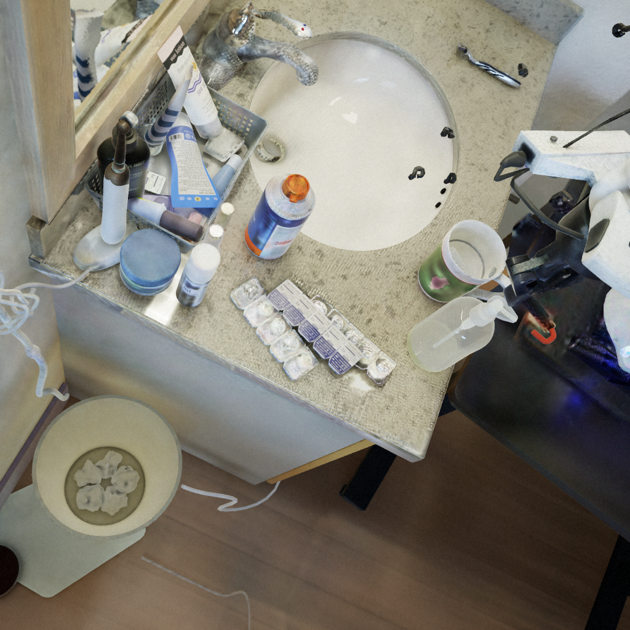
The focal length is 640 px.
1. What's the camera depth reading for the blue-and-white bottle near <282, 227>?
The depth is 80.5cm.
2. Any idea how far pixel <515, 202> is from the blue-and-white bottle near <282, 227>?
112.8cm
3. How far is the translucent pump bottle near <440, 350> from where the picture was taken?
Its depth is about 85.0cm.
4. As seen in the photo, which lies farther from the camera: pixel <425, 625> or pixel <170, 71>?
I think pixel <425, 625>.
